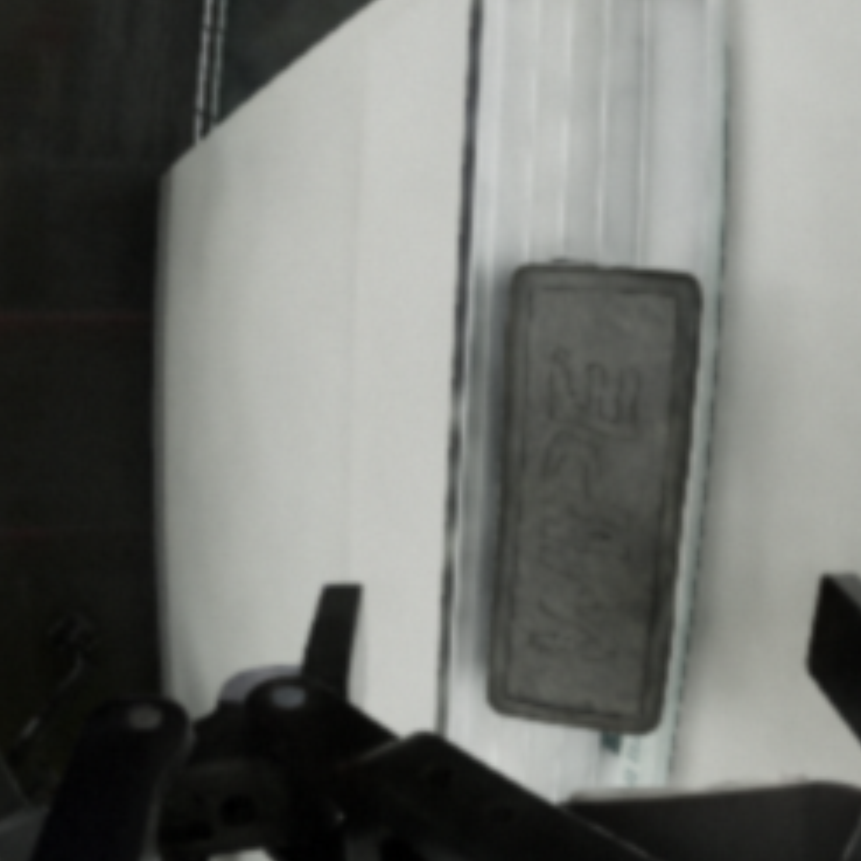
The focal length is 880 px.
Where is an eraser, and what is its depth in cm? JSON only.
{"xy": [554, 624], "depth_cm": 23.2}
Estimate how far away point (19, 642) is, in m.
1.201
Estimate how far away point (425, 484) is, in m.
0.414
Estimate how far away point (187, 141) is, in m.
1.237
